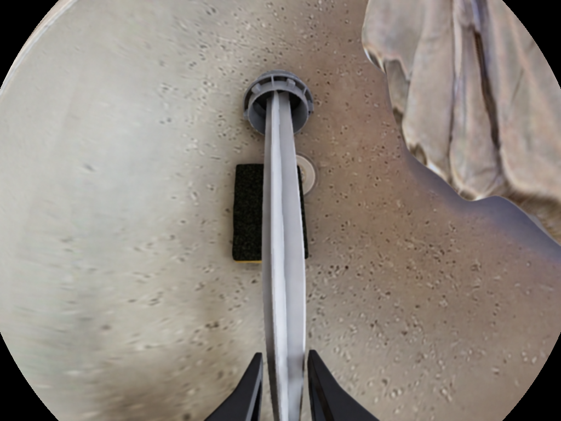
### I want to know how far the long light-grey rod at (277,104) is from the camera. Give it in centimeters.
The camera is 20.8 cm from the long light-grey rod at (277,104).

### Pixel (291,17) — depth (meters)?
Looks like 0.192 m.

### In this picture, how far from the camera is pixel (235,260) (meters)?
Looks like 0.194 m.

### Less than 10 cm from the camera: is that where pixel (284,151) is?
No.

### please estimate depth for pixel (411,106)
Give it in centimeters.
10.9 cm.

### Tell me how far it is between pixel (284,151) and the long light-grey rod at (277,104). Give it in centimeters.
Just about 7.7 cm.

